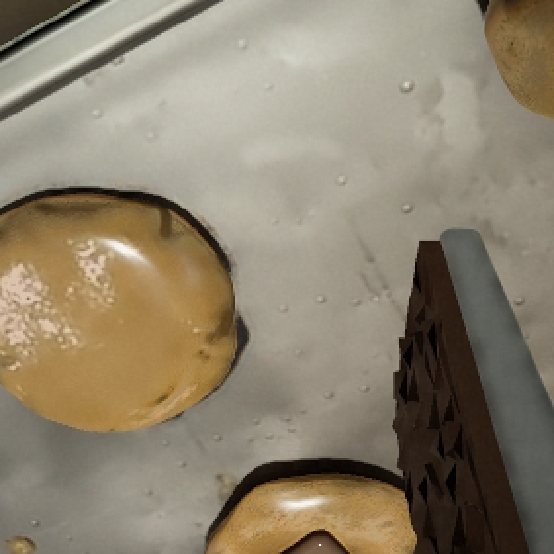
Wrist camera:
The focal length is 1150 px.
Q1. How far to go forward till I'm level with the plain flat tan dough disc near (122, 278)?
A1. 10.3 centimeters

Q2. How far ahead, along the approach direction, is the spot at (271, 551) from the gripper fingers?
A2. 9.2 centimeters

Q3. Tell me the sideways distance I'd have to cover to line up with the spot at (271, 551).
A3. 2.6 centimeters right

